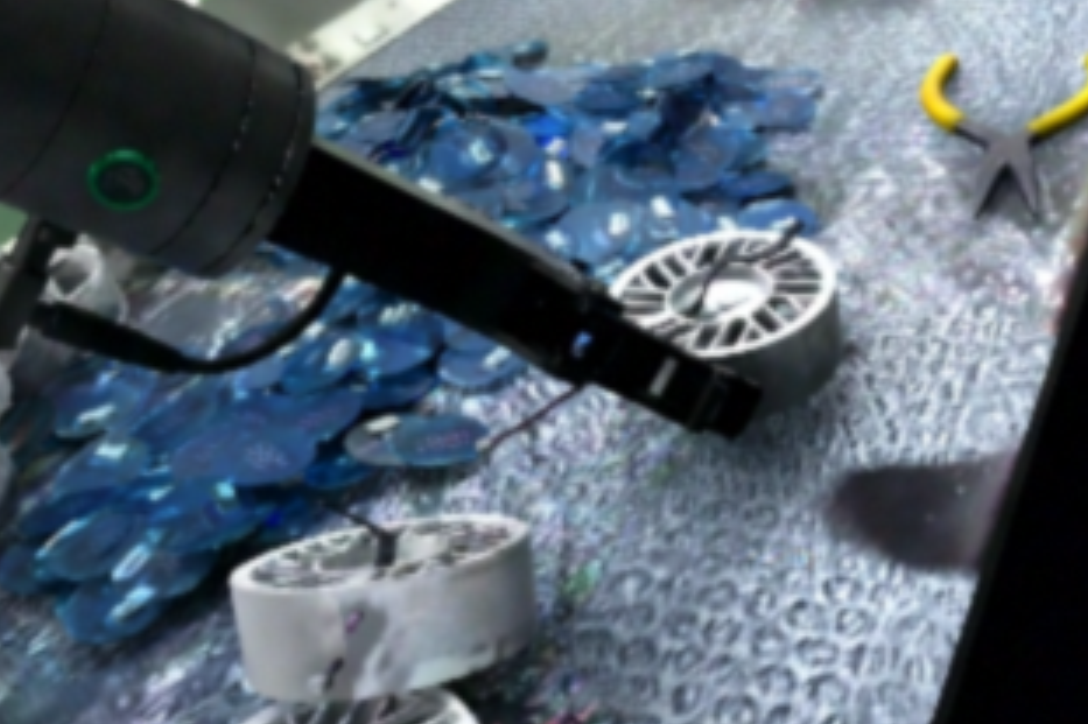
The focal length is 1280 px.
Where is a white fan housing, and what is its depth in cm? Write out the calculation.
Position in the image: (351, 603)
Edge pixels: (234, 610), (534, 580)
Size in pixels = sqrt((534 - 234)^2 + (610 - 580)^2) = 301 px
True size ≈ 7.2 cm
Depth = focal length * true size / size in pixels = 1280 * 7.2 / 301 = 30.6 cm
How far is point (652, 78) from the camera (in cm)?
61.5
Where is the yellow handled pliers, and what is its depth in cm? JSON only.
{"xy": [995, 145], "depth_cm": 53.8}
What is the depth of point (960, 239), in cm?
49.6
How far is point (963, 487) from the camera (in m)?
0.38
